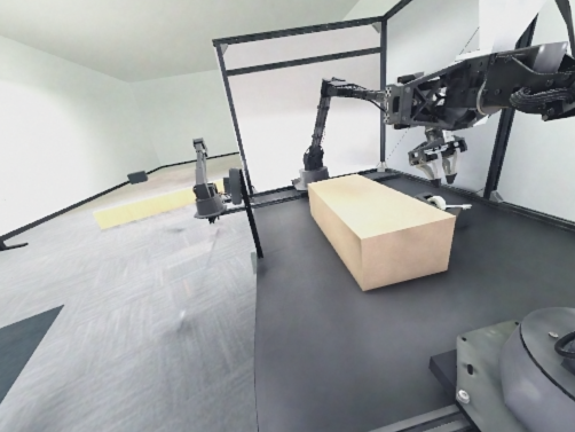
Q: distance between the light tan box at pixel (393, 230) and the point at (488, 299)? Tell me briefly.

About 19.6 cm.

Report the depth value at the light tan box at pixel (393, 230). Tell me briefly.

I'd say 39.2 cm.

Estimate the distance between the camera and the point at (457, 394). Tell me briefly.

Maybe 22.7 cm.

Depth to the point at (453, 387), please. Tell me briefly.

24.0 cm, roughly.

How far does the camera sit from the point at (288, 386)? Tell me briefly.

The point at (288, 386) sits about 30.2 cm away.

